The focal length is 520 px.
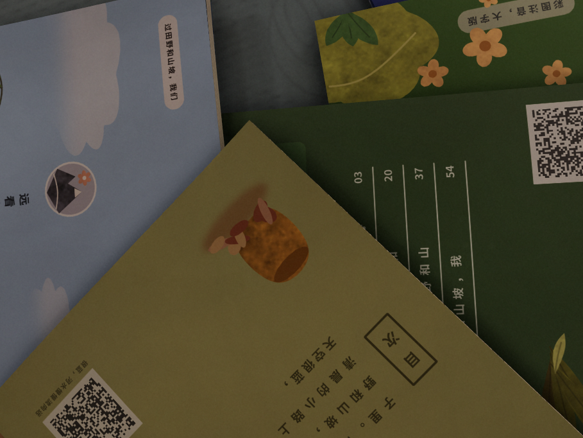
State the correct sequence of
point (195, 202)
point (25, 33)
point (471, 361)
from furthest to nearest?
point (25, 33), point (195, 202), point (471, 361)

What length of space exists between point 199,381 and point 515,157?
0.157 meters

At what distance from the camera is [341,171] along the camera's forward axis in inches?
8.88

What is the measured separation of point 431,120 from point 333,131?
4.2 centimetres

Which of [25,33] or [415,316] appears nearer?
[415,316]

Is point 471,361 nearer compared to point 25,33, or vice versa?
point 471,361

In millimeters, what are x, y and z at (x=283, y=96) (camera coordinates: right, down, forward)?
(-4, -59, 251)

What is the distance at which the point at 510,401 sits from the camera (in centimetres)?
19.5

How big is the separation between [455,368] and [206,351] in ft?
0.320

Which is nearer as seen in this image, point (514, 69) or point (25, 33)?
point (514, 69)

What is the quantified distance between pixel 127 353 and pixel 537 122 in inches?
7.61

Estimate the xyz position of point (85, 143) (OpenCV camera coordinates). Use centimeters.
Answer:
(-9.2, -3.4, 23.8)

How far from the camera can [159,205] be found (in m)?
0.229

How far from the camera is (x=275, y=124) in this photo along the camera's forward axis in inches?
9.21

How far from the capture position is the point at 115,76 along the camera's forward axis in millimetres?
239

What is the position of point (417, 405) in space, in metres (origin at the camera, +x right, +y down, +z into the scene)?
(0.048, 0.071, 0.200)

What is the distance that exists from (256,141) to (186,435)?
0.121 m

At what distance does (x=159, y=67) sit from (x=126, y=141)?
0.118 feet

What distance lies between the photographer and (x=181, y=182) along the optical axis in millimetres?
228

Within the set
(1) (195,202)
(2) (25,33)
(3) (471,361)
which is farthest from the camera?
(2) (25,33)

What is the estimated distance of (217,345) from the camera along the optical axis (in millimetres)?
213

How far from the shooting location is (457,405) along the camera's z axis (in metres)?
0.198

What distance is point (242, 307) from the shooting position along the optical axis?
0.696ft
